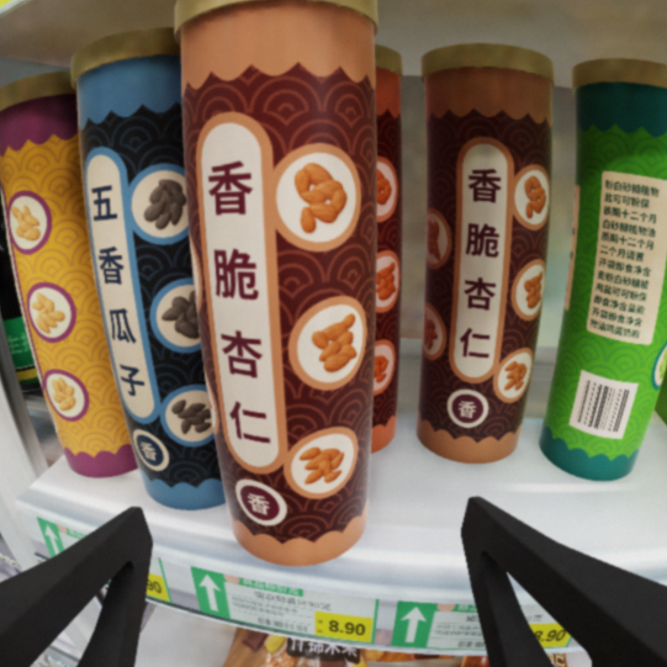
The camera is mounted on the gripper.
<question>What distance separates the green crisp can at pixel (635, 310) from the camera in mm?</question>
<answer>179 millimeters</answer>
<question>Tell me the distance between the snack can at pixel (282, 292) and the green crisp can at pixel (635, 310). Give it in mm.</question>
<answer>169 millimeters</answer>
<question>How far into the scene is the snack can at pixel (282, 292), counting from the camera in mm?</question>
<answer>130 millimeters</answer>
<question>Report the point-to-point distance between the spot at (271, 111) and the spot at (25, 171). Give it in mm.</question>
<answer>139 millimeters</answer>
